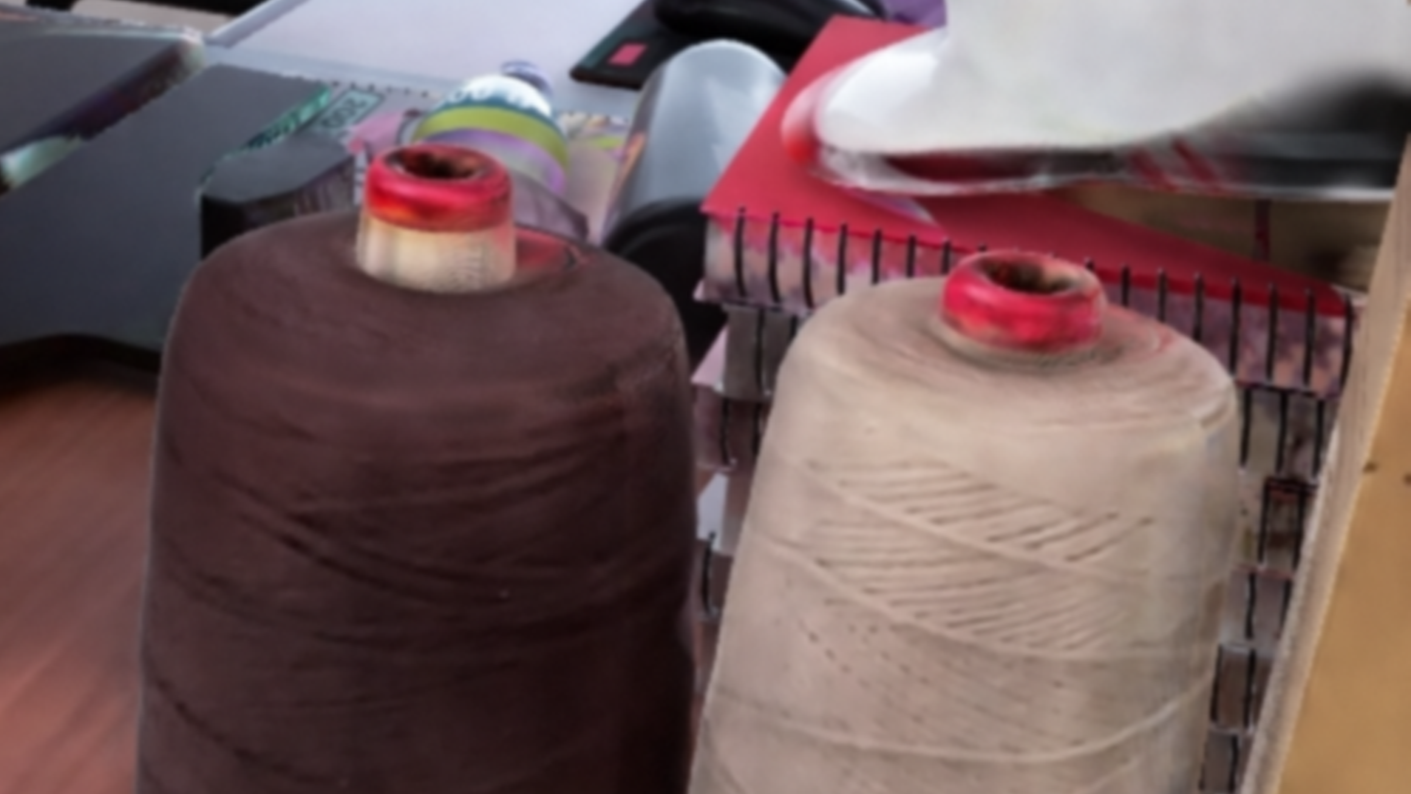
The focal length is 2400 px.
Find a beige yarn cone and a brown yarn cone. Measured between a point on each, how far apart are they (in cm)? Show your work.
Beige yarn cone: pixel (967, 514), depth ≈ 45.9 cm
Brown yarn cone: pixel (378, 415), depth ≈ 48.5 cm
Difference in the image plane ≈ 11.6 cm
Depth difference = 48.5 - 45.9 = 2.6 cm
Straight-line distance = sqrt(difference in the image plane^2 + depth difference^2) = sqrt(11.6^2 + 2.6^2) = 11.9 cm
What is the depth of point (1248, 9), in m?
0.54
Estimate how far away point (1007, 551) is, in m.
0.46
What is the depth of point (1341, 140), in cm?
54.4
